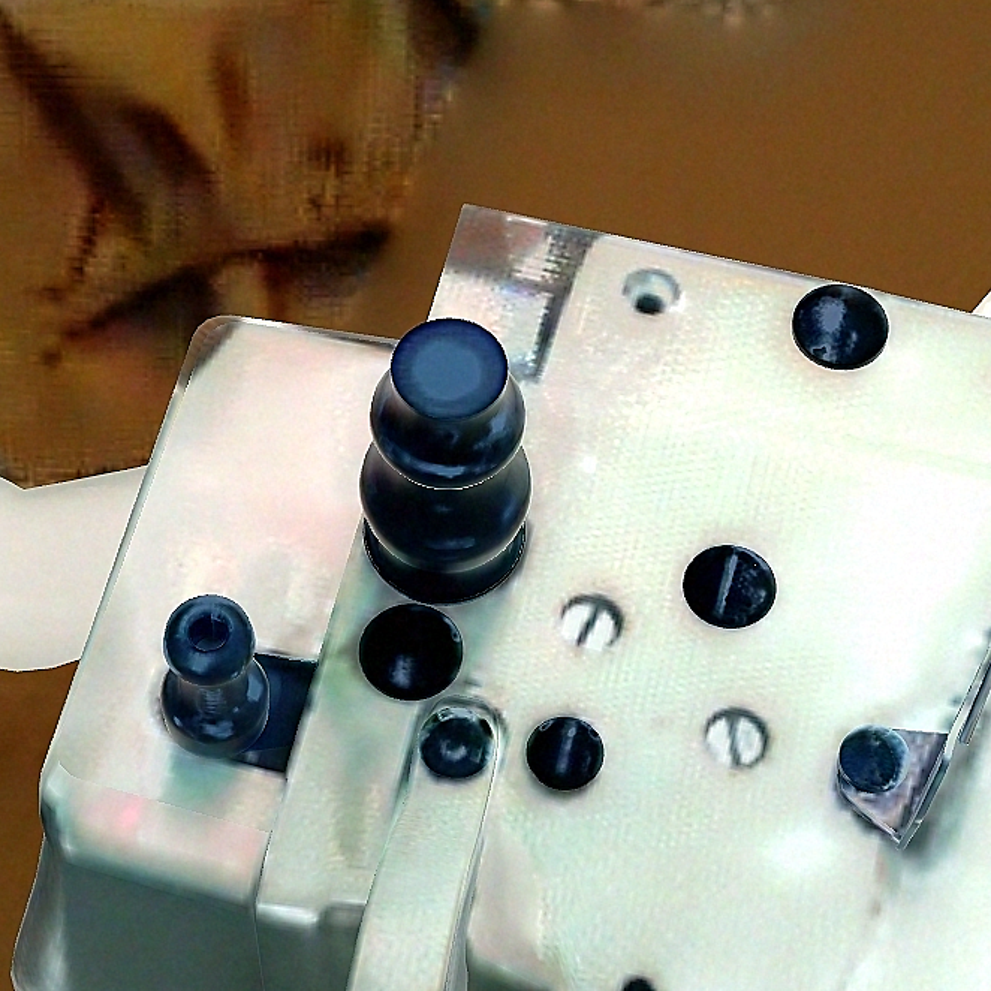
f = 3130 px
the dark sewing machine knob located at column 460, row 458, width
Best guess: 1.9 cm.
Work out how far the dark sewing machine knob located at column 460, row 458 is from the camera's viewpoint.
About 34.3 cm.
